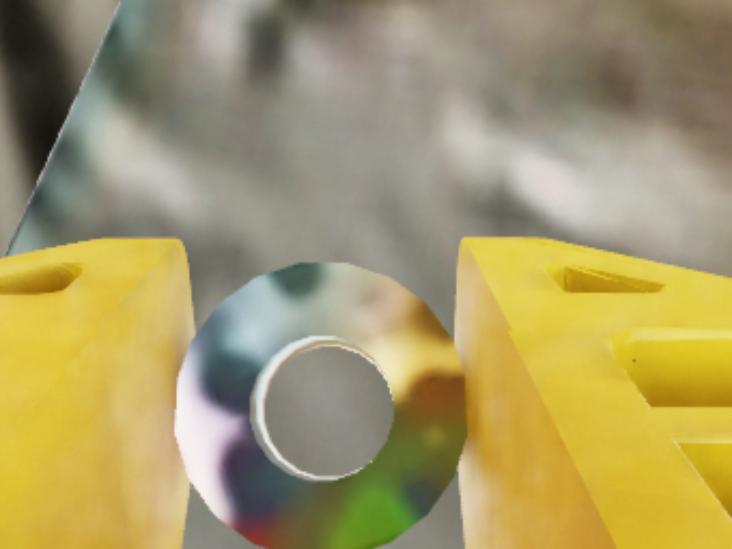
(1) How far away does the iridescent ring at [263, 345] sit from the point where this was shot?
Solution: About 7.9 cm from the camera.
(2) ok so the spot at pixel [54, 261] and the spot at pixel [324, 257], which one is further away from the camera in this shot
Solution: Probably the spot at pixel [324, 257].
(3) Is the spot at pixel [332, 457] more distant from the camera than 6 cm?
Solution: Yes.
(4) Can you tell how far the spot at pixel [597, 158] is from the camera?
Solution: It's roughly 11.0 cm from the lens.
